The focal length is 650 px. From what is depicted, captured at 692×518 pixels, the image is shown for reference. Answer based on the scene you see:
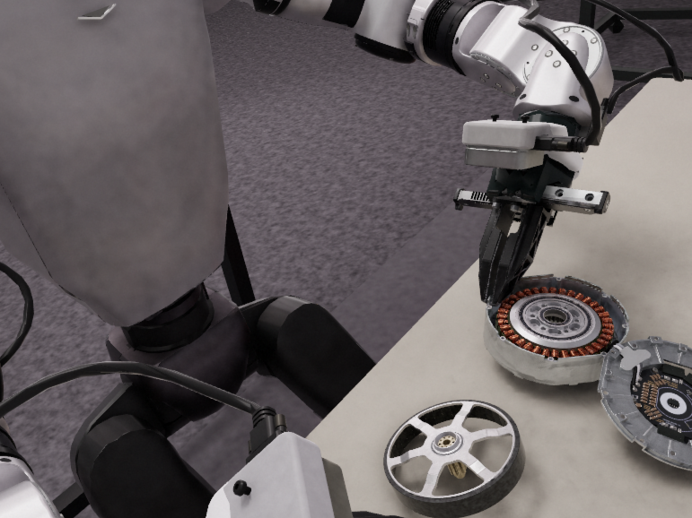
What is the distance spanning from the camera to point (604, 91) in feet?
1.664

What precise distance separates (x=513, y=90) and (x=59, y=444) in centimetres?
147.0

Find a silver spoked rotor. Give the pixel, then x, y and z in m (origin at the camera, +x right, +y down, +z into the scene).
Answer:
[443, 453], at (0.059, 0.119, 0.390)

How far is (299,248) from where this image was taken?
2.181 m

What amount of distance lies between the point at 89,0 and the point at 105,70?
4.3 cm

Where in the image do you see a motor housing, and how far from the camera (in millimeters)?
(537, 326), 471 millimeters

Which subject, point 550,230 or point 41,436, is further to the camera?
point 41,436

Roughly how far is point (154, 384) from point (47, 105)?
29.6 cm

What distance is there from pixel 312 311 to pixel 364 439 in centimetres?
29.0

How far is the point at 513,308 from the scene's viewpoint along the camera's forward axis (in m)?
0.483

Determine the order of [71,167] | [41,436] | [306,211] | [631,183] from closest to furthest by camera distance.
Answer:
[71,167] → [631,183] → [41,436] → [306,211]

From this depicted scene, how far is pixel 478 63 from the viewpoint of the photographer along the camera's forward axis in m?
0.539

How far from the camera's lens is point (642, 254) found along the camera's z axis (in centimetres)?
57.9

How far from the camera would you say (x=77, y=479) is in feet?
1.998

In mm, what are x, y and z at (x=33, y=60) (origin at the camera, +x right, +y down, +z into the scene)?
(-197, -125, 404)

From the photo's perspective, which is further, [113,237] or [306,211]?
[306,211]

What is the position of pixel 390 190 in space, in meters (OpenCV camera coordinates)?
(0.159, -0.245, 2.424)

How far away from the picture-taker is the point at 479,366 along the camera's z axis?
490 mm

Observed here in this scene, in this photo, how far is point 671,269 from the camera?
0.557 m
